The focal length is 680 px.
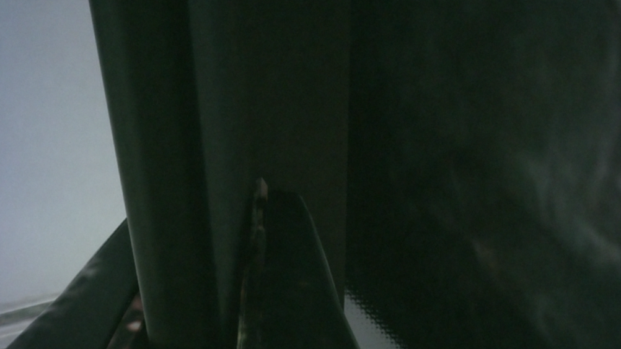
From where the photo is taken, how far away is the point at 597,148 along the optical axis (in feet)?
0.25

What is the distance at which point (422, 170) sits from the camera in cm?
11.8

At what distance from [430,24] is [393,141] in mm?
28

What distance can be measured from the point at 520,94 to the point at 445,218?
1.27 inches

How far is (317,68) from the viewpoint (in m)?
0.08

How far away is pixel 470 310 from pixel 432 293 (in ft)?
0.04

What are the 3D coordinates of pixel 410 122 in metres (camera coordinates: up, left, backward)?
(0.009, -0.018, -0.119)

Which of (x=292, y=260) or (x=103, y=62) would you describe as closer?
(x=103, y=62)

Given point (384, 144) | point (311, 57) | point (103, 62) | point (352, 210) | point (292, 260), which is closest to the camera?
point (103, 62)

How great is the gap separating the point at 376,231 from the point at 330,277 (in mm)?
86

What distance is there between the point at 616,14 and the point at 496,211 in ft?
0.12

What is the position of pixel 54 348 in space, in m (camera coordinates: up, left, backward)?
(-0.013, 0.019, -0.051)

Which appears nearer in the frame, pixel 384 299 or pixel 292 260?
pixel 292 260

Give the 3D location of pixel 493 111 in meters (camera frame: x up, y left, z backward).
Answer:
(0.009, -0.025, -0.094)

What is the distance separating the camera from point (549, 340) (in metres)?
0.09

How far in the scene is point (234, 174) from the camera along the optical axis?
0.206 ft

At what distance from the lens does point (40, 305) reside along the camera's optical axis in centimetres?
41.1

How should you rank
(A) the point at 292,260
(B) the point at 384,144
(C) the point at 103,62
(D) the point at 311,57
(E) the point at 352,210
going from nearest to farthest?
1. (C) the point at 103,62
2. (A) the point at 292,260
3. (D) the point at 311,57
4. (B) the point at 384,144
5. (E) the point at 352,210

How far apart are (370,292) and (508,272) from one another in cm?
6.1

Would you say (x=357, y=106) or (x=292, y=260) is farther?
(x=357, y=106)

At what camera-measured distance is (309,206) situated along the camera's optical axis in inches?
3.61

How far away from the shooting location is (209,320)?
0.05 metres

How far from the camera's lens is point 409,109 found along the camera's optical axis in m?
0.12
